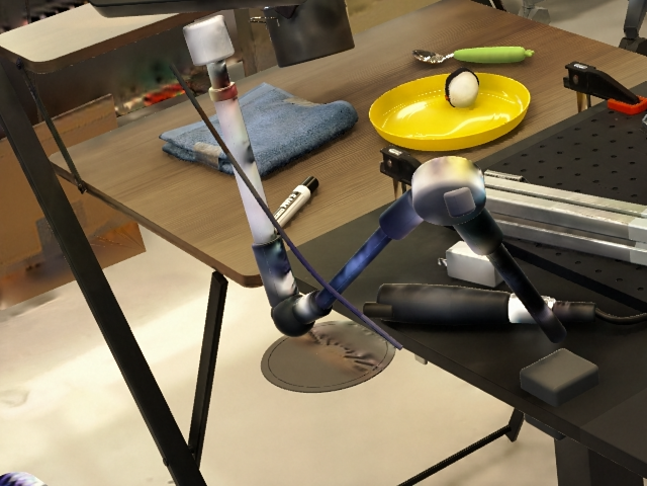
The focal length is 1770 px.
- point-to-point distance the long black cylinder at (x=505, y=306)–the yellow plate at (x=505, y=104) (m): 0.55
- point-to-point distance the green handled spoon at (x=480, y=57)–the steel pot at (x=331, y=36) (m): 0.28
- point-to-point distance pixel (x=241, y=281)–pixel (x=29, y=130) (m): 0.43
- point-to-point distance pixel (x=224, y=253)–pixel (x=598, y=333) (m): 0.45
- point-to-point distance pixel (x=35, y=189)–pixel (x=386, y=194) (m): 0.44
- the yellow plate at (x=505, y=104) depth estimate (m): 2.03
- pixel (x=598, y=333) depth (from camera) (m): 1.51
